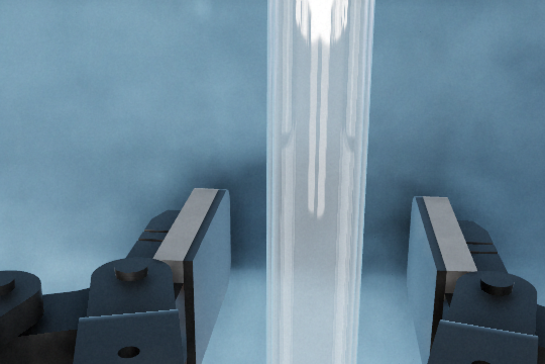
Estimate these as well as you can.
Relative to the TCP, is point (508, 60) off to the right? Yes or no?
Yes.
Please say whether point (149, 127) lies to the right of the robot's hand. Yes or no?
No.
What is the depth gap between the gripper fingertips and point (149, 127), along the approach direction only (centimeters)? Leave out the unit.
1.0
Given the gripper's current pointing direction, how far ahead of the fingertips is point (508, 60) (centimeters)? Leave out the unit.
1.0
